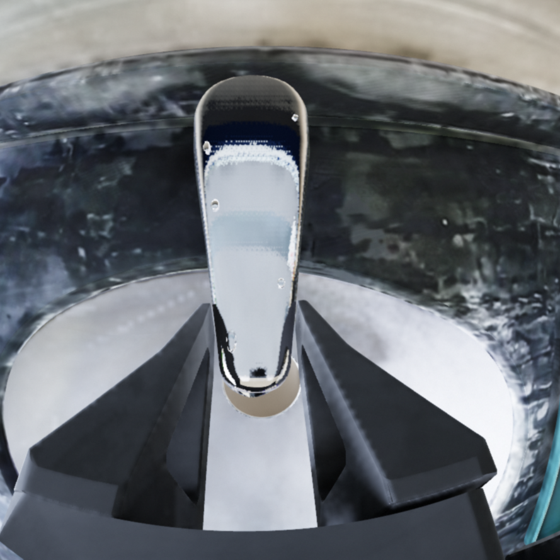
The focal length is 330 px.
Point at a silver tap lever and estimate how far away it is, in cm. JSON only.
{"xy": [262, 226], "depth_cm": 11.2}
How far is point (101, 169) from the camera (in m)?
0.257
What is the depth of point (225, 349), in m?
0.098
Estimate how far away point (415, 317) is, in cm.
27.1
